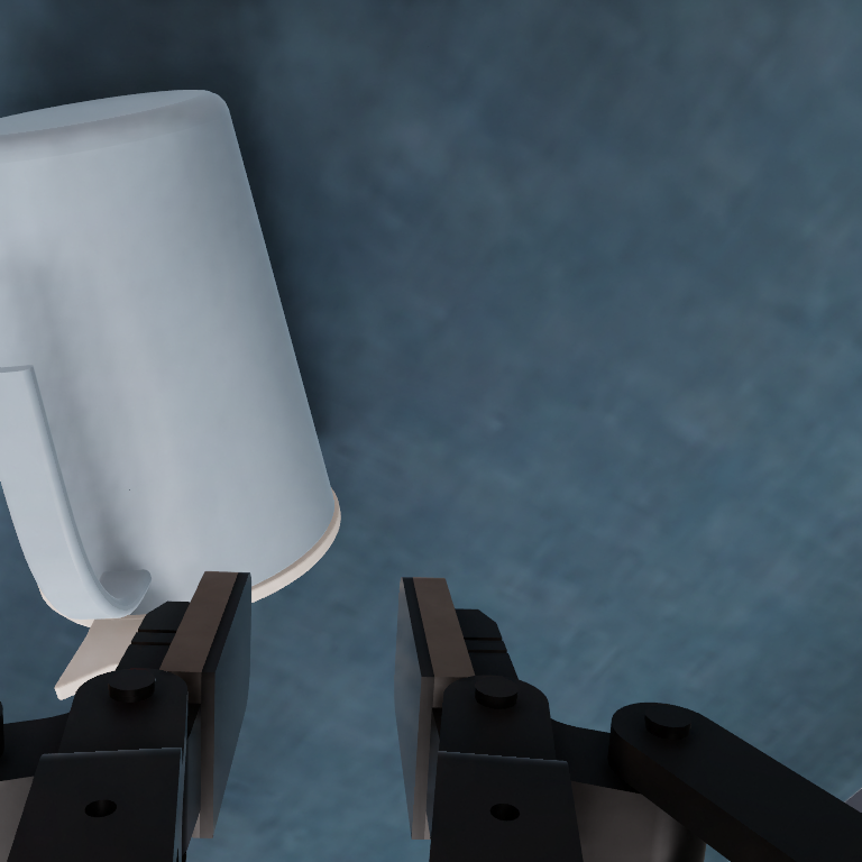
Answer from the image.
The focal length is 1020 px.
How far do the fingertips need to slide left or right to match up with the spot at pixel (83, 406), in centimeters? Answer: left 5.3 centimetres
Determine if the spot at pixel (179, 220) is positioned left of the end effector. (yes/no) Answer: yes
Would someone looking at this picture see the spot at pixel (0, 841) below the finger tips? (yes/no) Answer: yes
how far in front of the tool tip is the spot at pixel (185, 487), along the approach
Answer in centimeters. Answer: 8.0 centimetres
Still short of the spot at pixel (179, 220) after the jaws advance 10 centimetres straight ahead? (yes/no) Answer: no
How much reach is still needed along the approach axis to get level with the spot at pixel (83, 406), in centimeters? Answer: 7.7 centimetres
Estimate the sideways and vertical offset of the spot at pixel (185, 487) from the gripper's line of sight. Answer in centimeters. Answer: left 3.3 centimetres; up 0.3 centimetres
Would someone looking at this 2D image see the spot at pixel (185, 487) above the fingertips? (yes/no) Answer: yes
